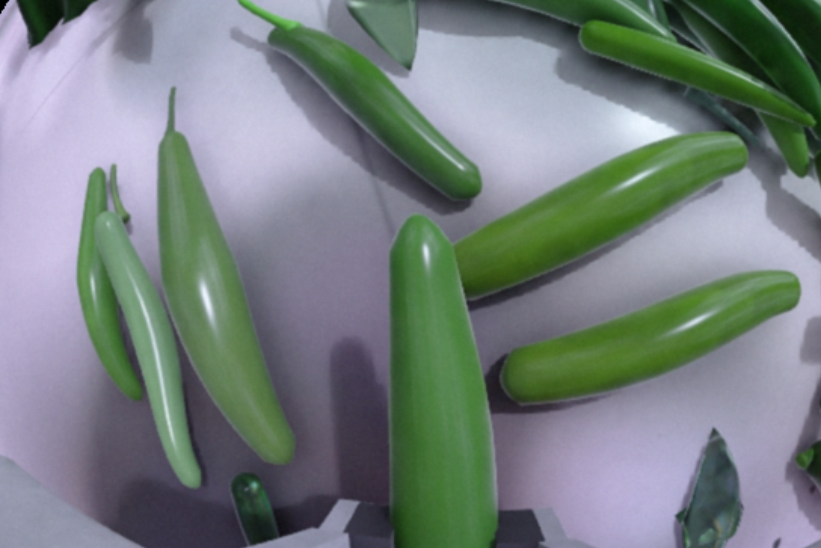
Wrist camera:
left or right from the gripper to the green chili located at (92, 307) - left
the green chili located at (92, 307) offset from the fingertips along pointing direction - 20 millimetres
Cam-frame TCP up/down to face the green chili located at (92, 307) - up
